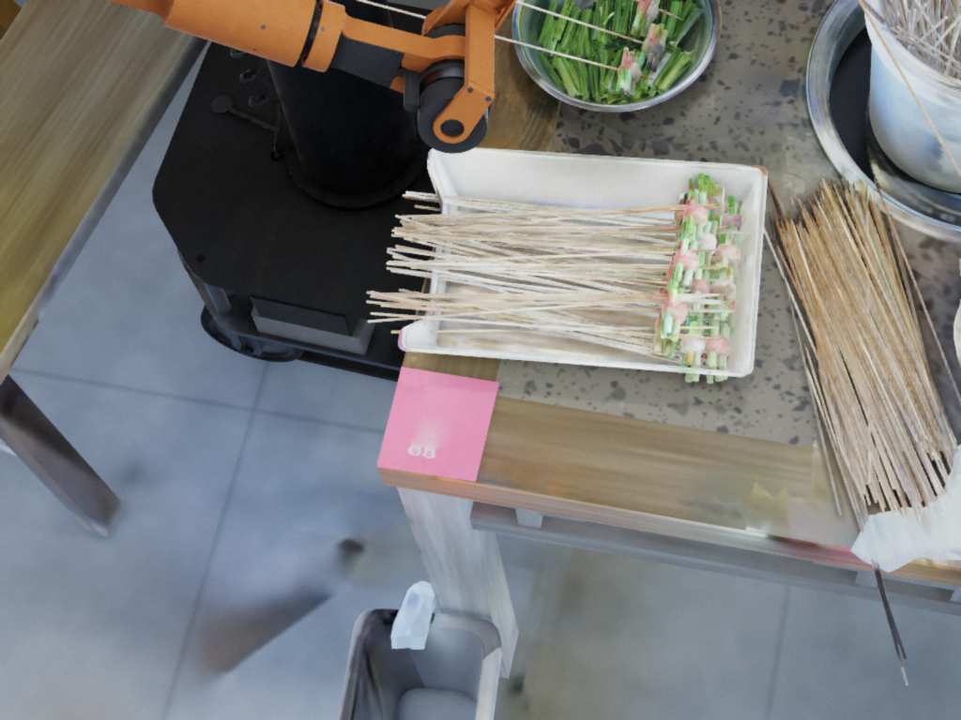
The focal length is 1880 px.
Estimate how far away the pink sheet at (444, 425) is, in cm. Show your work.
Physical size ≈ 10.1 cm
Edge pixels: (390, 413), (486, 435)
Size in pixels = √((486 - 390)² + (435 - 413)²) = 98 px
Depth = focal length × physical size / size in pixels = 1880 × 10.1 / 98 = 193.8 cm
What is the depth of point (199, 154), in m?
2.491
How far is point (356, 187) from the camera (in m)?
2.411
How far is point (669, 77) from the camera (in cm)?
202.1
